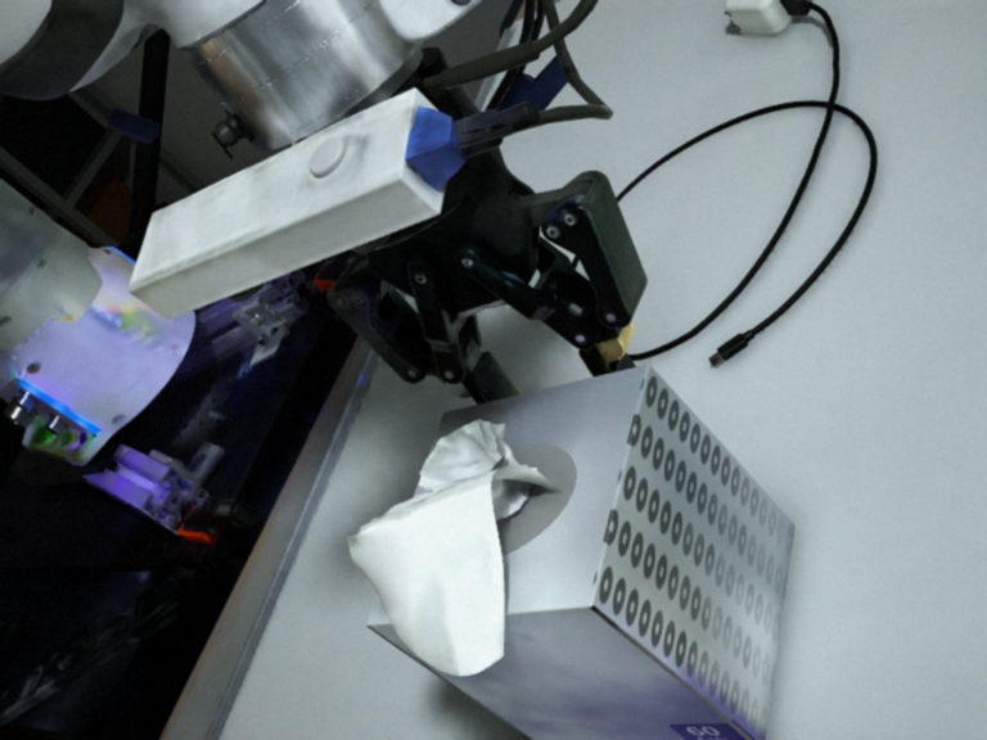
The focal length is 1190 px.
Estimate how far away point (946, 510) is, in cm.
50.1
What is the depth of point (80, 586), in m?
1.03
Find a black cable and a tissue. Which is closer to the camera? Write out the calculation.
Black cable: pixel (733, 343), depth ≈ 63.9 cm
Tissue: pixel (460, 607), depth ≈ 43.3 cm
Comparison: 43.3 < 63.9
Closer to the camera: tissue
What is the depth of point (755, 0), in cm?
79.6
